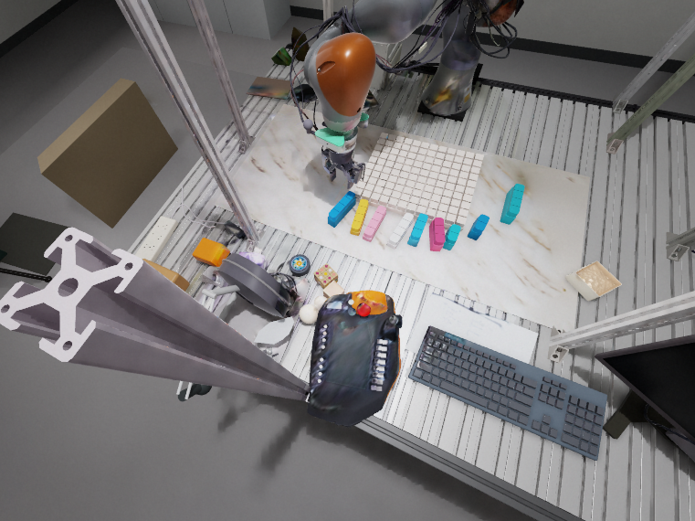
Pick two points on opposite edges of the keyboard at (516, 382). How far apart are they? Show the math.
Actual size ~ 15.5 cm
Edge pixels: (502, 419), (525, 363)
Size in pixels = sqrt((525 - 502)**2 + (419 - 363)**2) = 61 px
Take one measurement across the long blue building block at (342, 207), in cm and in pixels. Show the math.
Actual size ~ 13.6 cm
Edge pixels: (328, 223), (355, 194)
Size in pixels = sqrt((355 - 328)**2 + (223 - 194)**2) = 40 px
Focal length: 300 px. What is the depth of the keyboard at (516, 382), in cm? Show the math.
Distance from the camera = focal length * actual size / size in pixels = 300 * 15.5 / 61 = 76.2 cm
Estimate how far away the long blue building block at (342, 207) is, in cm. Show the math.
Distance from the camera = focal length * actual size / size in pixels = 300 * 13.6 / 40 = 102.0 cm
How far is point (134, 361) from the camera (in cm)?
11.3
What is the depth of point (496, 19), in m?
0.903
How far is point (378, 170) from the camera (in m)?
1.078
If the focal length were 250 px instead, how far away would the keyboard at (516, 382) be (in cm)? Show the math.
Distance from the camera = focal length * actual size / size in pixels = 250 * 15.5 / 61 = 63.5 cm
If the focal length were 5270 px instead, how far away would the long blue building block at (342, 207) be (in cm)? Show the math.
Distance from the camera = focal length * actual size / size in pixels = 5270 * 13.6 / 40 = 1791.8 cm
